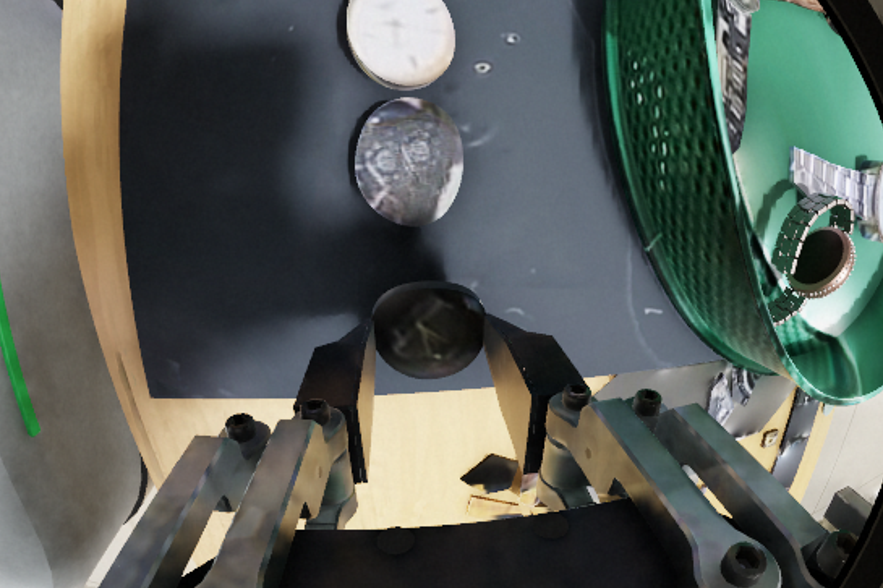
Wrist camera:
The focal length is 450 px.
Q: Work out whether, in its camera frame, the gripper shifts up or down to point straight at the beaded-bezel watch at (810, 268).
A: up
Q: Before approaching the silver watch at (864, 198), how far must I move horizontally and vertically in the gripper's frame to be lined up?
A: right: 239 millimetres; up: 58 millimetres
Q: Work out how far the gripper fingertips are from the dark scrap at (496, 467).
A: 83 millimetres
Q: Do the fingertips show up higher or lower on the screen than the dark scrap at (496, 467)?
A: higher
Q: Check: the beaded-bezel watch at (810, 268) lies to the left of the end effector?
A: no
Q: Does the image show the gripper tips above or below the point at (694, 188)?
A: below
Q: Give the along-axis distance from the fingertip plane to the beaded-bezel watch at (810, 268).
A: 6 millimetres
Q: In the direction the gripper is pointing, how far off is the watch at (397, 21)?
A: 18 millimetres
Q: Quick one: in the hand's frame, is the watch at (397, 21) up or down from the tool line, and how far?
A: up: 96 millimetres
